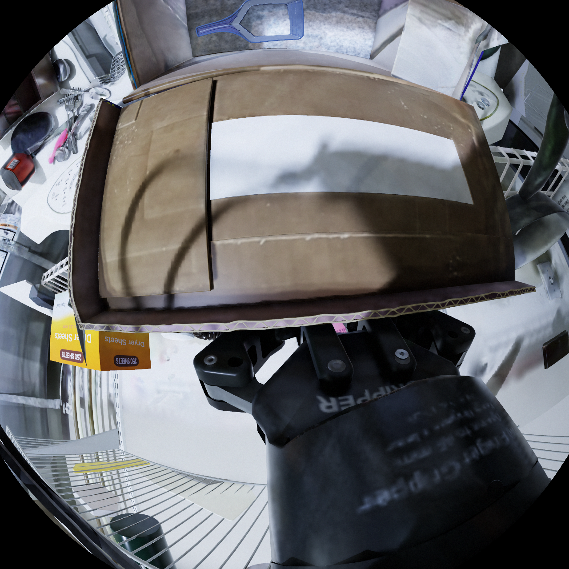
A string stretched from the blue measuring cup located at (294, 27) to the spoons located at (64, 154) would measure 56 cm.
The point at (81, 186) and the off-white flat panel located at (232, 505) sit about 47 cm from each other.
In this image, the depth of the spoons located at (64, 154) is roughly 30 cm.
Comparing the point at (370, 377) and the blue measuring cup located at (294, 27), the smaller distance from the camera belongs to the point at (370, 377).
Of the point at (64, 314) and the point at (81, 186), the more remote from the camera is the point at (64, 314).
